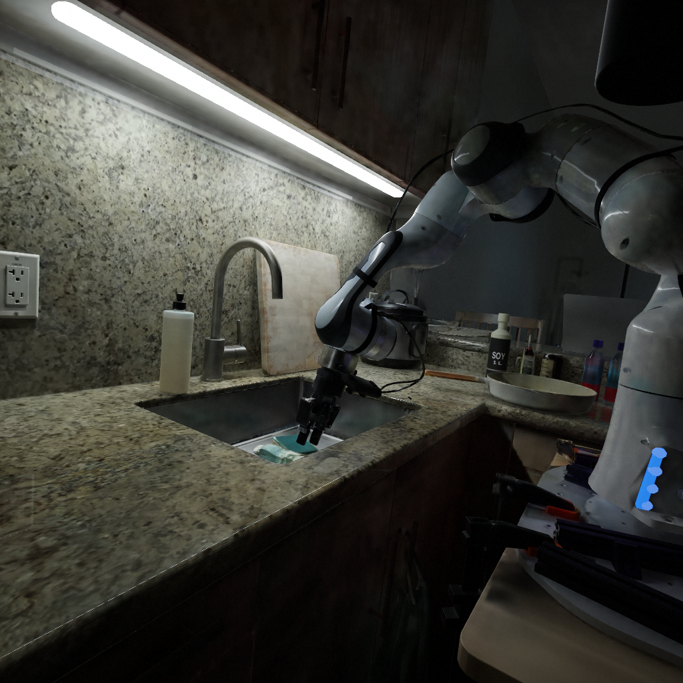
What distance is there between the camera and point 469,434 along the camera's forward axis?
1.19m

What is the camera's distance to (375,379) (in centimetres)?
131.7

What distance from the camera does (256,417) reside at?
1.12 metres

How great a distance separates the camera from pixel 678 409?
48.3 centimetres

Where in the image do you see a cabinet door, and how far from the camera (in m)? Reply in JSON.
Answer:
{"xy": [363, 115], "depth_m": 1.014}

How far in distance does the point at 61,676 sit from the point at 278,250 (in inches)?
41.35

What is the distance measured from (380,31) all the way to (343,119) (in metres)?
0.27

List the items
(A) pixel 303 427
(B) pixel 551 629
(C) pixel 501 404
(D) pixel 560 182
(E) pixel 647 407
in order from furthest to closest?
(C) pixel 501 404
(A) pixel 303 427
(D) pixel 560 182
(E) pixel 647 407
(B) pixel 551 629

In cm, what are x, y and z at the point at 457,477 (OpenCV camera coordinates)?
(31.6, 37.0, 116.2)

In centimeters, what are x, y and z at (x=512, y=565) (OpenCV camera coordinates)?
(18.8, 24.6, 47.1)

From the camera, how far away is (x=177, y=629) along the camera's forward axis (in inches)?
16.51

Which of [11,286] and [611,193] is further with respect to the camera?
[11,286]

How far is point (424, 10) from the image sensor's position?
3.832 ft

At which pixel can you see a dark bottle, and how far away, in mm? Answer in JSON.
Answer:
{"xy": [495, 363], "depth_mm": 1489}

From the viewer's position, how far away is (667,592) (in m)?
0.43

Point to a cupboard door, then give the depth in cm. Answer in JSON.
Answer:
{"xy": [441, 29], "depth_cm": 126.3}

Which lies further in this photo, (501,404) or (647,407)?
(501,404)

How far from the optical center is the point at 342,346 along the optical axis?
2.823 feet

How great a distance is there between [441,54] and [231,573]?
1445mm

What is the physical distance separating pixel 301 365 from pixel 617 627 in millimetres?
1002
